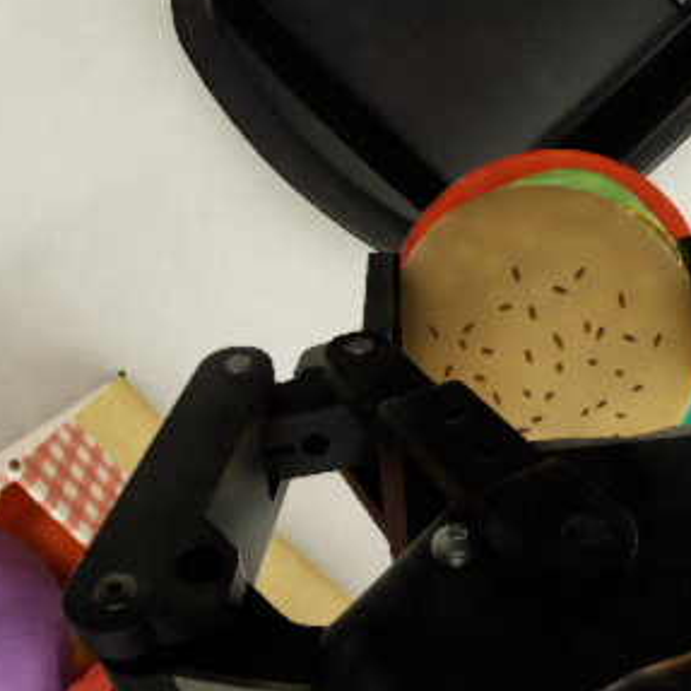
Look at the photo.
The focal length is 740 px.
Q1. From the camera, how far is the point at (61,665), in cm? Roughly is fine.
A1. Somewhere near 23 cm.

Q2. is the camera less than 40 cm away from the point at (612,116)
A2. Yes.

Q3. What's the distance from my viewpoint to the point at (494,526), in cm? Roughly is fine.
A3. Maybe 8 cm.

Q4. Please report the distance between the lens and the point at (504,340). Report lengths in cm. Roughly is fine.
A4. It's roughly 14 cm from the lens.

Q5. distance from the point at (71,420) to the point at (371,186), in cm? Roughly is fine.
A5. I get 13 cm.

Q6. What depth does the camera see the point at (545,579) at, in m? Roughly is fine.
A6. It's roughly 0.07 m from the lens.

